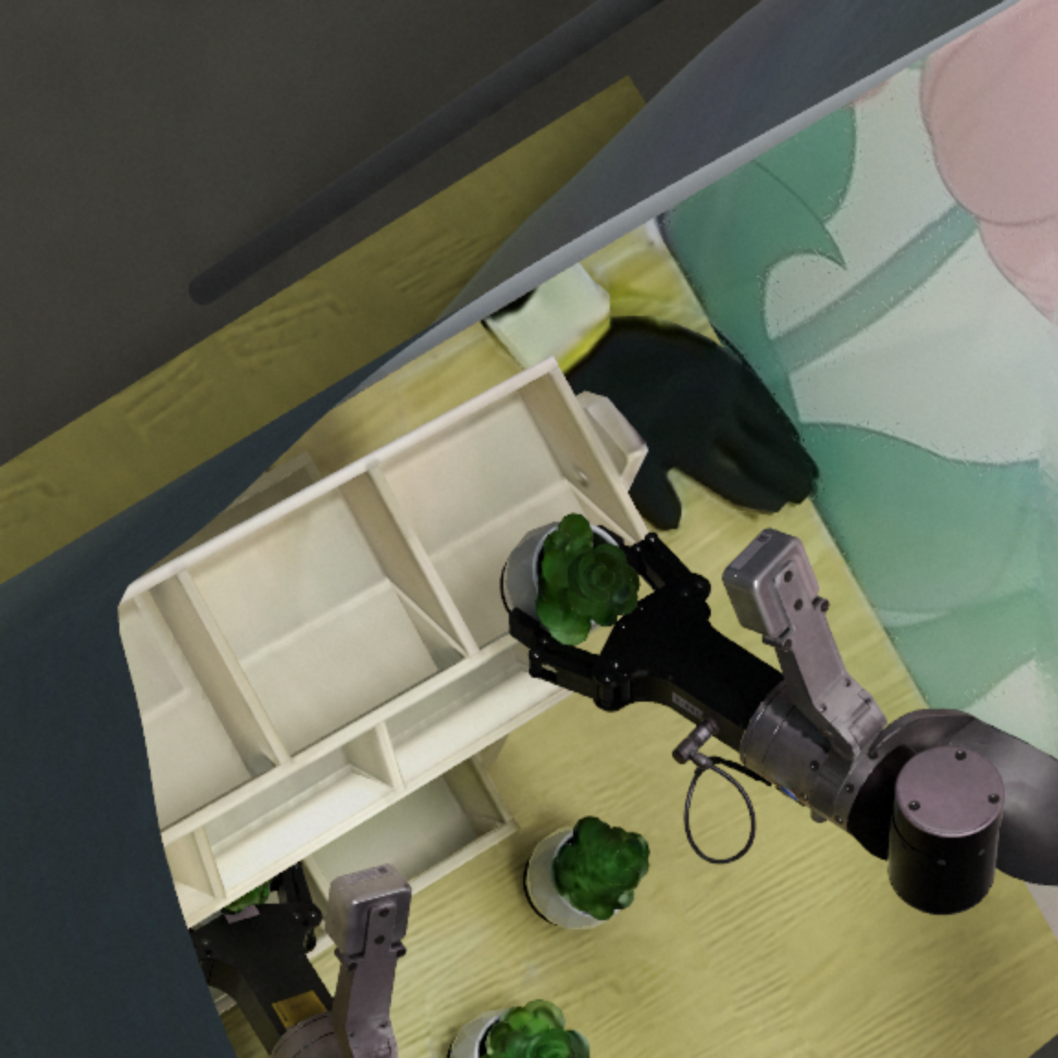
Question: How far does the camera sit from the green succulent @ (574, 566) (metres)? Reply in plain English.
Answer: The distance from the camera to the green succulent @ (574, 566) is 2.83 meters.

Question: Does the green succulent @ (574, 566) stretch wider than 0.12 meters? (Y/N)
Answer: N

